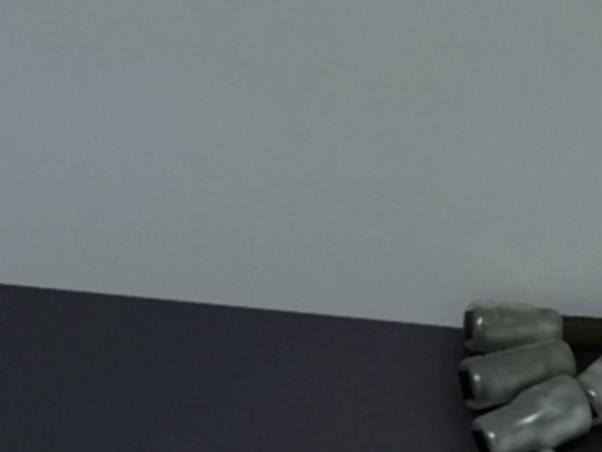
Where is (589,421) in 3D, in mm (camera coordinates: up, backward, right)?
(-41, -743, 61)

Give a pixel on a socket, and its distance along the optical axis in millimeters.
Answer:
[543, 421], 738 millimeters

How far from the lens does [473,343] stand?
2.481 ft

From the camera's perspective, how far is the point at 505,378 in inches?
29.41

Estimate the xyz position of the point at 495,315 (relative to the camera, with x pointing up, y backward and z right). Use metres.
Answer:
(-0.019, -0.756, 0.042)

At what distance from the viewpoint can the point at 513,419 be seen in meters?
0.738

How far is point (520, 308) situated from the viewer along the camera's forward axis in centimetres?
75.9

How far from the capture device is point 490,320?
75.5 cm

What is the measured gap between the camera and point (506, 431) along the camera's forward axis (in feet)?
2.416

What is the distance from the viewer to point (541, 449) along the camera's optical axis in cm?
74.3

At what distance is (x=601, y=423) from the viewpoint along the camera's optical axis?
2.460 feet
